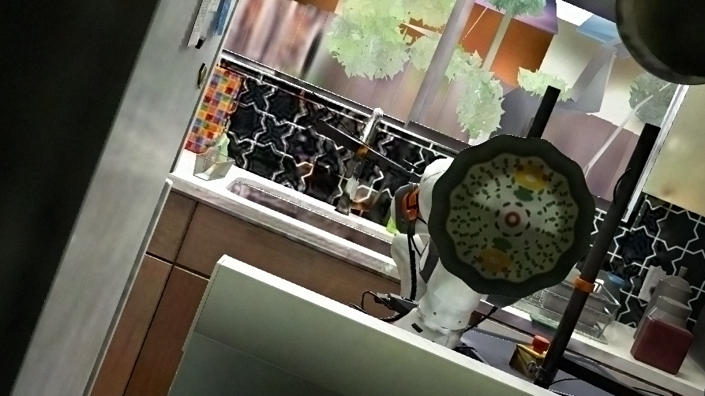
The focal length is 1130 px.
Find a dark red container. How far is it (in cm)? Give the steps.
Pixel: (660, 338)
Endpoints: (638, 334), (686, 356)
Span in the image = √((686 − 638)² + (356 − 334)²) = 53 px
True span ≈ 14.9 cm
Distance = focal length × true span ÷ span in the image = 1130 × 14.9 ÷ 53 = 317.7 cm
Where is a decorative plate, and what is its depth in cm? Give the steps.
Pixel: (511, 244)
Endpoints: (435, 246), (587, 186)
Span in the image = √((587 − 435)² + (246 − 186)²) = 163 px
True span ≈ 21.8 cm
Distance = focal length × true span ÷ span in the image = 1130 × 21.8 ÷ 163 = 151.1 cm
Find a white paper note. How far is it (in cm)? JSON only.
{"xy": [199, 23], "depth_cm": 188.8}
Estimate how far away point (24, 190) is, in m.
1.629
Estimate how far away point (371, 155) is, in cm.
293.5
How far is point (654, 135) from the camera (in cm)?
235.8
